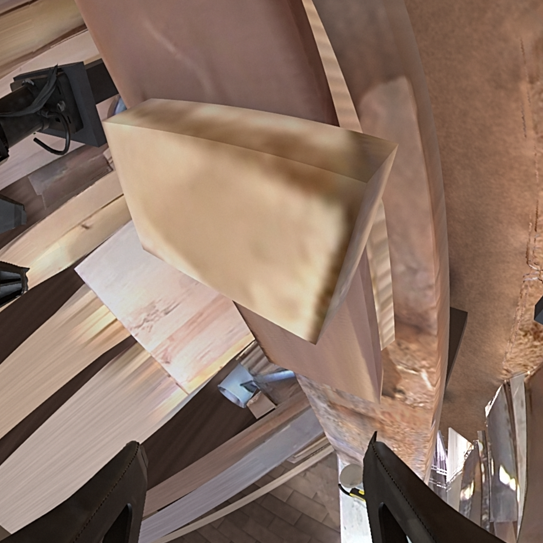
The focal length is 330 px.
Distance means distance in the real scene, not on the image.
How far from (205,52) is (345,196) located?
9.5cm

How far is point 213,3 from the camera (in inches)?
4.11

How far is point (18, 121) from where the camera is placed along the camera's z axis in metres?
0.271

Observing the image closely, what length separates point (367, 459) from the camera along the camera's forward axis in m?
0.089

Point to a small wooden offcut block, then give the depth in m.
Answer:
(205, 210), 0.143 m

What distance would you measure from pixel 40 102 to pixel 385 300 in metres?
0.367

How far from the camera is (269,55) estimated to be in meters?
0.111

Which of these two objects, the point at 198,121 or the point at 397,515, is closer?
the point at 397,515

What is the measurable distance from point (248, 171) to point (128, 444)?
0.317ft

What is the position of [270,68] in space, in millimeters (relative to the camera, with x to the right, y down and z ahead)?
(0, -80, 115)

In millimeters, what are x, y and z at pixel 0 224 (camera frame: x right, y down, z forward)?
(-167, -30, 157)

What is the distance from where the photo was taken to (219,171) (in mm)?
120

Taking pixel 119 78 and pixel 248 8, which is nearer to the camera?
pixel 248 8

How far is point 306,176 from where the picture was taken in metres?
0.099

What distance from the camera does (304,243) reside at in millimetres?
120

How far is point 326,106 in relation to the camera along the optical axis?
0.403 ft

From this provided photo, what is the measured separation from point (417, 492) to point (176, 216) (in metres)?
0.152

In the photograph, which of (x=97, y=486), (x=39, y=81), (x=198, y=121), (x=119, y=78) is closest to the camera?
(x=97, y=486)
